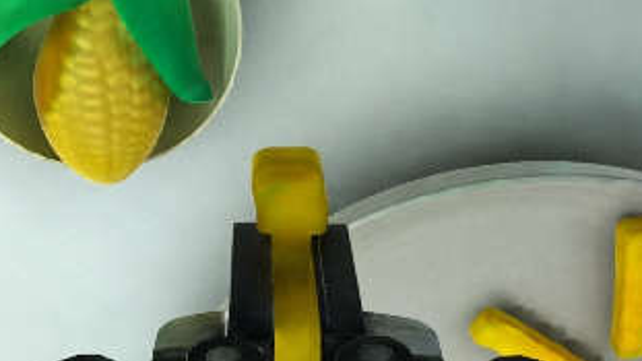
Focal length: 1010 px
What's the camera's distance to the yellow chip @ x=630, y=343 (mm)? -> 350 millimetres
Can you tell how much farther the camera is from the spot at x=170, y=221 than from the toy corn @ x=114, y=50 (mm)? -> 83 millimetres
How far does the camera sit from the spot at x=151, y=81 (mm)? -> 262 millimetres
